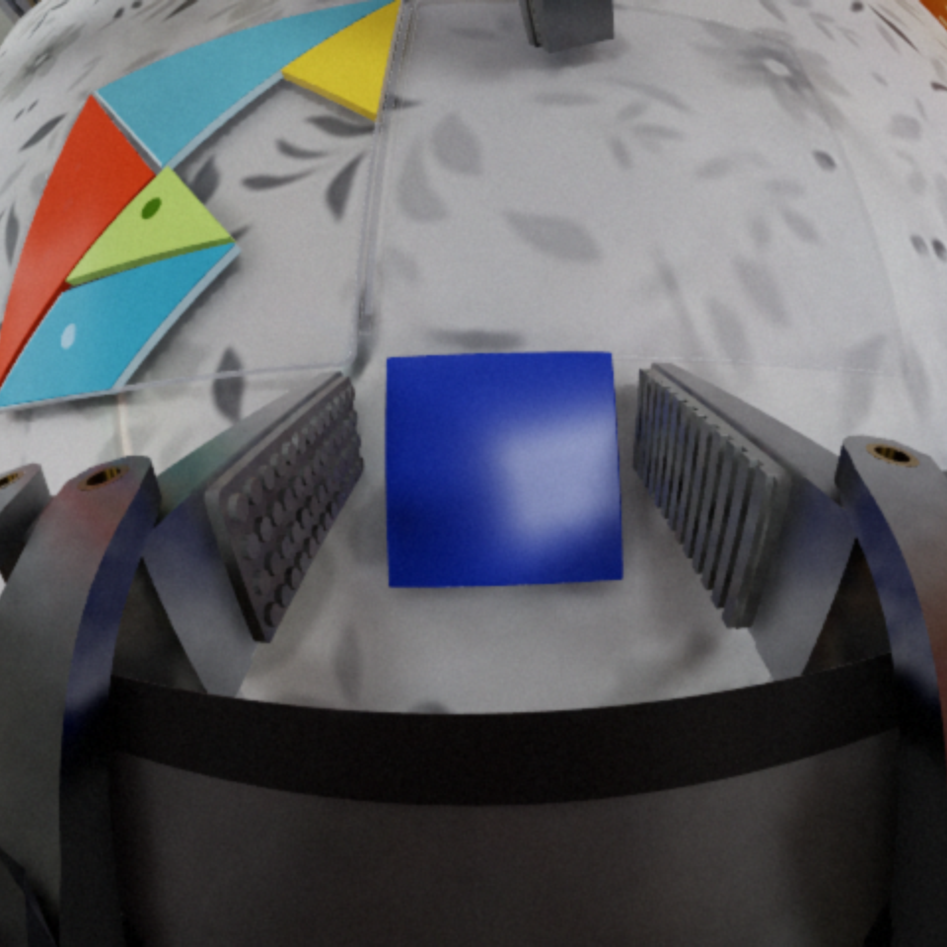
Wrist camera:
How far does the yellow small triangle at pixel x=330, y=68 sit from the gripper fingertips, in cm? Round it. Around 12 cm, I'd say.
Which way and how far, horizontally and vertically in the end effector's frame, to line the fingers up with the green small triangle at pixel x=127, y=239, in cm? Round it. It's 11 cm left and 5 cm up.
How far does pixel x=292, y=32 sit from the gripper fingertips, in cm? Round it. Around 16 cm, I'd say.
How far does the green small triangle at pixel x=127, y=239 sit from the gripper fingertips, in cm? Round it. Around 12 cm, I'd say.
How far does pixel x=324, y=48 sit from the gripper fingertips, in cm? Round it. Around 14 cm, I'd say.
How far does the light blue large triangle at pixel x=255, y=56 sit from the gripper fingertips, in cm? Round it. Around 15 cm, I'd say.
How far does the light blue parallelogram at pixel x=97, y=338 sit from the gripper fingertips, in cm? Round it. Around 11 cm, I'd say.
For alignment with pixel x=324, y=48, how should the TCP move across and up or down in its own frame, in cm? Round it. Move 6 cm left and 11 cm up.
